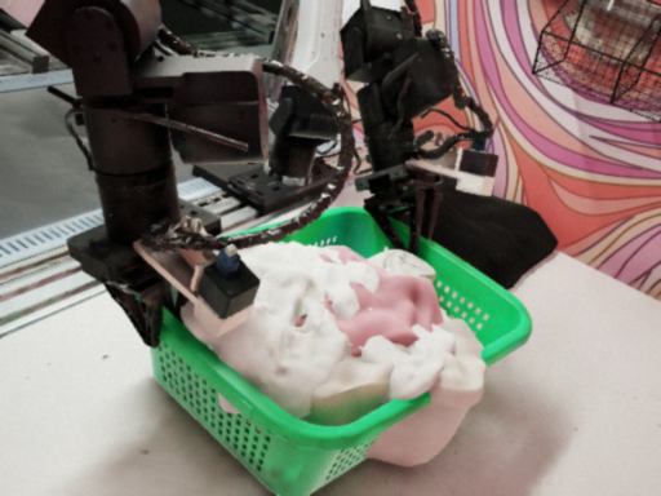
The segment joining the black wire basket near [612, 98] and the green plastic basket near [292, 459] has a length of 691 millimeters.
The z-distance from the camera to the green plastic basket near [292, 459] is 599 millimeters.
Out of the black wire basket near [612, 98] and the surface at [120, 62], the one further from the camera is the black wire basket near [612, 98].
The segment joining the surface at [382, 51] and the surface at [293, 336] has a length of 406 millimeters.
Along the camera's viewing axis, the surface at [466, 255] is 1082 millimeters out.
Taking depth into account, the surface at [87, 9] and the surface at [466, 255] are 705 millimeters apart.
Of the two, the surface at [87, 9] and the surface at [536, 266], the one nearest the camera is the surface at [87, 9].
The surface at [229, 477] sits 643 millimeters from the camera.
